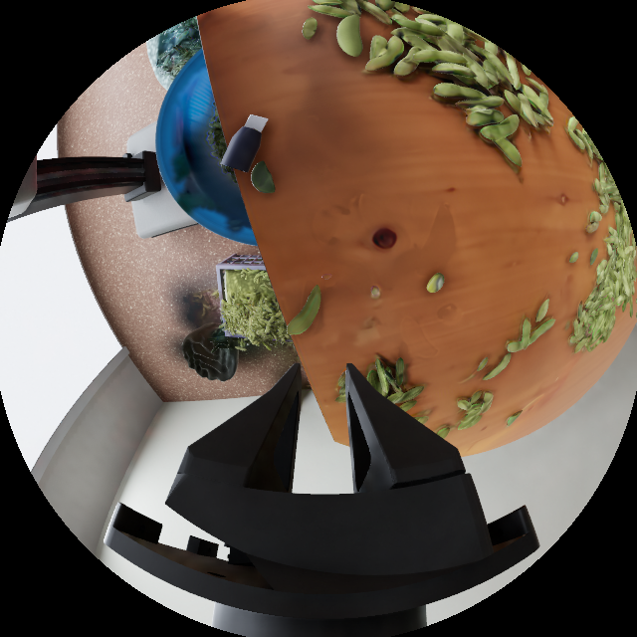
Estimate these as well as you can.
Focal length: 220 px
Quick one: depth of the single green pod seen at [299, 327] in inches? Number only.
6.5
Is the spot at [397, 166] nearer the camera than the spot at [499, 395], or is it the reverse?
spot at [397, 166]
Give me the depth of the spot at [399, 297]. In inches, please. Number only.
6.1
